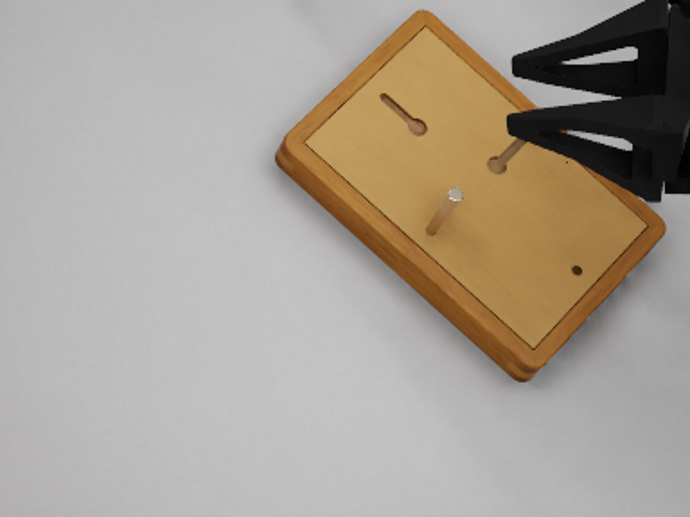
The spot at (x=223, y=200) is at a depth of 1.53m.
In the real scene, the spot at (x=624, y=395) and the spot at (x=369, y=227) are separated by 0.16m, point to point.
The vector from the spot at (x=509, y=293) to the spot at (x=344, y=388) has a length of 0.10m.
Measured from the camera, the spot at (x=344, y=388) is 1.51m away.
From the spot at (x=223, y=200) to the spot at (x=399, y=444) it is 0.15m.
